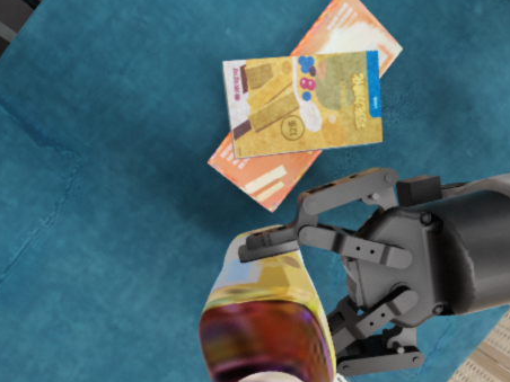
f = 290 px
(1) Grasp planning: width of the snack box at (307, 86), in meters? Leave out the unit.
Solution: 0.090
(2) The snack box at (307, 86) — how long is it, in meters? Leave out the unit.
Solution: 0.152
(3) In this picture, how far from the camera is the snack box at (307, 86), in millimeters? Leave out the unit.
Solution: 281
